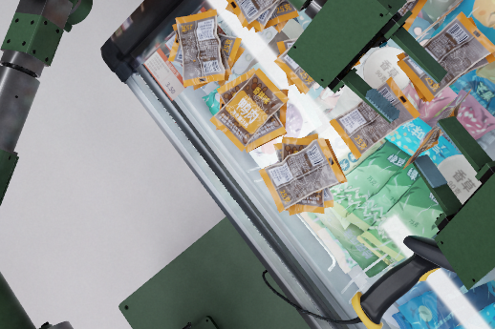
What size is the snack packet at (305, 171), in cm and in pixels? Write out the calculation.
True span: about 11.3 cm
Opposite edges: (269, 190), (333, 157)
Span in pixels = sqrt((333 - 269)^2 + (190 - 157)^2) = 72 px
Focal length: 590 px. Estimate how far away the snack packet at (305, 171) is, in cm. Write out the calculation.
Distance = focal length * true span / span in pixels = 590 * 11.3 / 72 = 92.6 cm
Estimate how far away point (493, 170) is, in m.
0.611
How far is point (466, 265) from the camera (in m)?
0.670
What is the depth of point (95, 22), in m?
1.951
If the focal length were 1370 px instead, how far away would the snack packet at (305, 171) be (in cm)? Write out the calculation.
Distance = focal length * true span / span in pixels = 1370 * 11.3 / 72 = 215.0 cm
